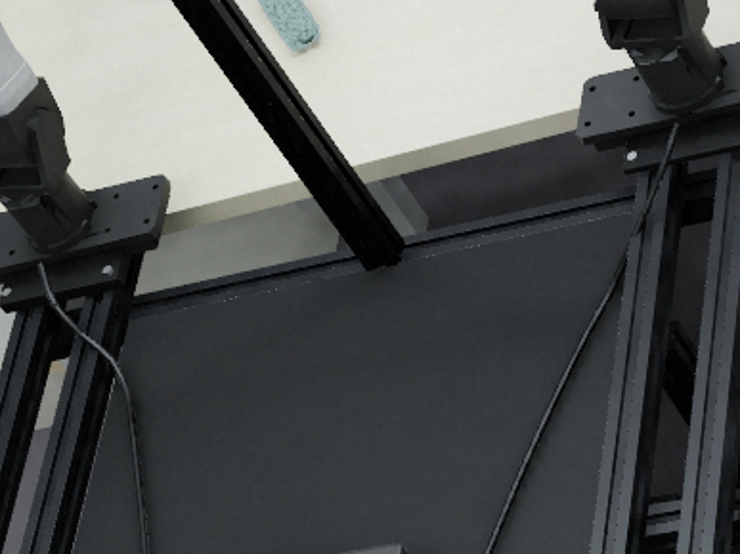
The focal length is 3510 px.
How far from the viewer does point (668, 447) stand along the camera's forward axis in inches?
146.69

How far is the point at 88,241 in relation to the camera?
10.146ft

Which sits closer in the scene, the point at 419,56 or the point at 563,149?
the point at 419,56

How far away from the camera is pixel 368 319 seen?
294.2 centimetres

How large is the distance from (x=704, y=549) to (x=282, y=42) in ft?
2.78

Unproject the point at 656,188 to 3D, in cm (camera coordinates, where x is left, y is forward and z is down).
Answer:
(-23.0, 281.2, -7.1)

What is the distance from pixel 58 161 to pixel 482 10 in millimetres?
403

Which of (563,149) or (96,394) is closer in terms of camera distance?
(96,394)

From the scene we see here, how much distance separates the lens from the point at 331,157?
290.6 centimetres

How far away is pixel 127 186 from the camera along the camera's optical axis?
311.8 centimetres

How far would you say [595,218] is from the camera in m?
2.90

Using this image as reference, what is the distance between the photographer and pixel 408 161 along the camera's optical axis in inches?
120.66

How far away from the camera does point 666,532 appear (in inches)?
104.10

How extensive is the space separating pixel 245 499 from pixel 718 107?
19.67 inches

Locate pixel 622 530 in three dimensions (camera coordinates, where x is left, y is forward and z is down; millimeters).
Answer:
(-189, 2624, 190)

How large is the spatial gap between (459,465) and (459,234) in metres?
0.26

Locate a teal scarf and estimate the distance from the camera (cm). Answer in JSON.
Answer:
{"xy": [293, 14], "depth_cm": 322.7}
